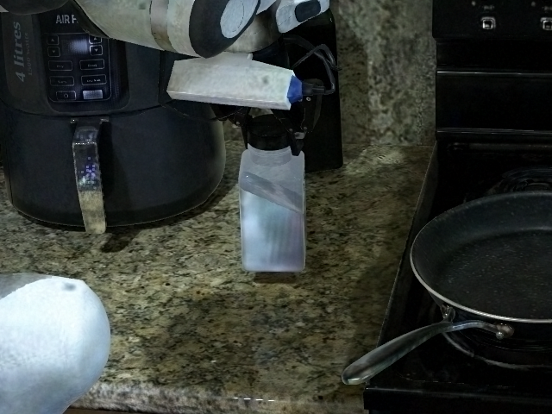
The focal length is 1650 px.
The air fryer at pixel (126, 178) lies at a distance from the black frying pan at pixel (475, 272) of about 0.48 m.
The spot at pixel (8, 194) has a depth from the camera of 2.14 m.
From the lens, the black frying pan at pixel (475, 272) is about 1.81 m away.
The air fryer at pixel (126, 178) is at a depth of 2.04 m.
